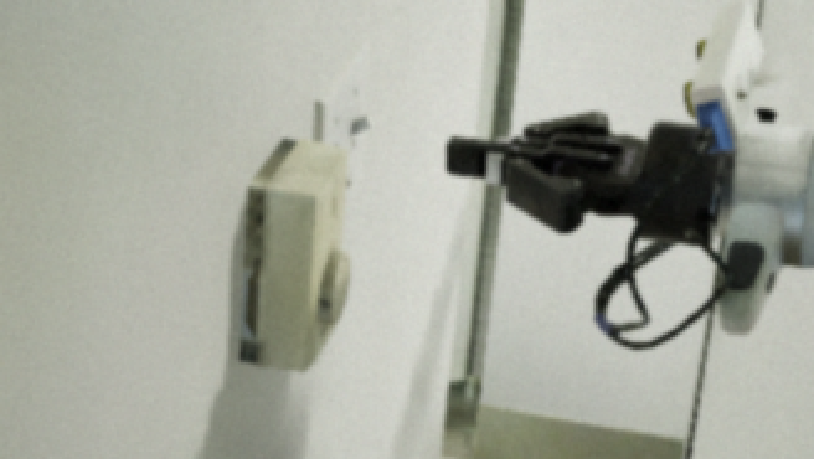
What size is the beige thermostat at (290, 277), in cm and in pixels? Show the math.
True size ≈ 13.2 cm
Endpoints: (284, 369), (300, 139)
Size in the image = √((300 - 284)² + (369 - 139)²) = 231 px
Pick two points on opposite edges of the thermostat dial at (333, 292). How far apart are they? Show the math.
True size ≈ 4.4 cm
Endpoints: (329, 324), (339, 249)
Size in the image = √((339 - 329)² + (324 - 249)²) = 76 px
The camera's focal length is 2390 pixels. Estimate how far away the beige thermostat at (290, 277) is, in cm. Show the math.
Distance = focal length · true size / size in the image = 2390 · 13.2 / 231 = 136.6 cm
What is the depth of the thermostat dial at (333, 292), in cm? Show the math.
Distance = focal length · true size / size in the image = 2390 · 4.4 / 76 = 138.4 cm
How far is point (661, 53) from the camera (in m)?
3.147
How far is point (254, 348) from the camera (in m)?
1.368
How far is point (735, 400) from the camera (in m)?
3.377
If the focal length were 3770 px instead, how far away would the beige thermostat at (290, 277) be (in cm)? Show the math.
Distance = focal length · true size / size in the image = 3770 · 13.2 / 231 = 215.4 cm
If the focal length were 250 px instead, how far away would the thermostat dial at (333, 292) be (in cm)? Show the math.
Distance = focal length · true size / size in the image = 250 · 4.4 / 76 = 14.5 cm
